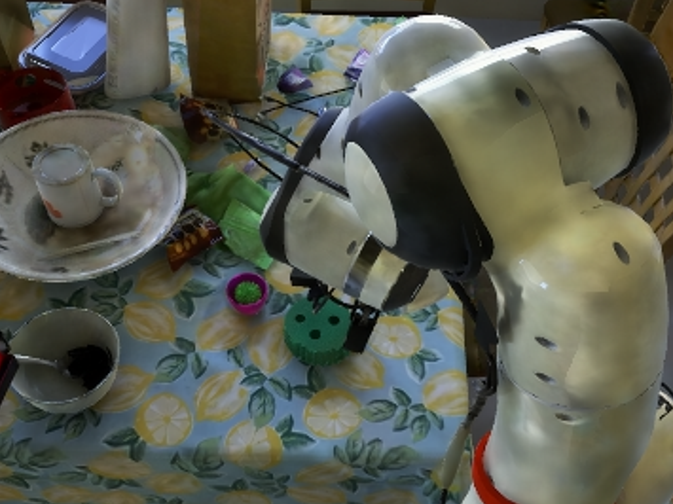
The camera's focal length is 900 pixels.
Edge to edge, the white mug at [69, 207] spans 10 centimetres.
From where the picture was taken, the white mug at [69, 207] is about 131 centimetres away.
